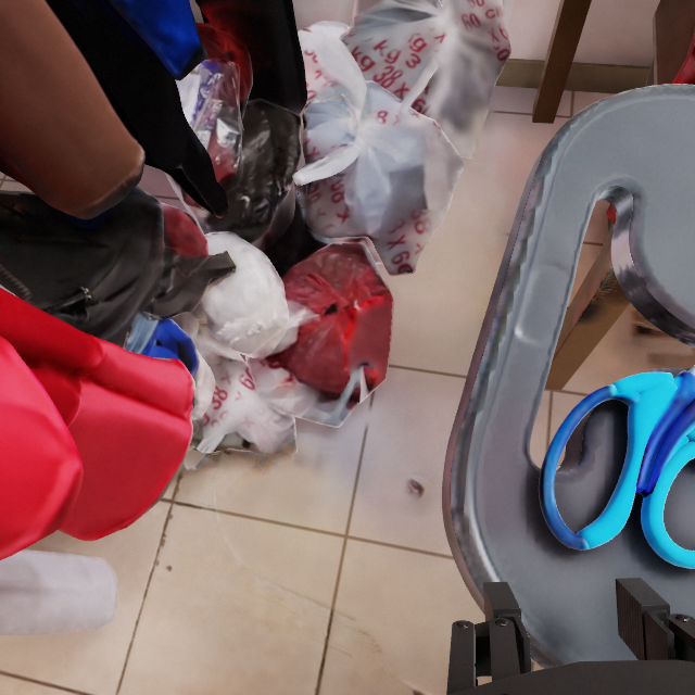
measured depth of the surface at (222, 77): 973 mm
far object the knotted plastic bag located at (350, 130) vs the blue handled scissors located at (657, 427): The knotted plastic bag
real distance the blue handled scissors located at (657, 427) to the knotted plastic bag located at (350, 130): 911 mm
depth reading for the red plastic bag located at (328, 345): 1061 mm
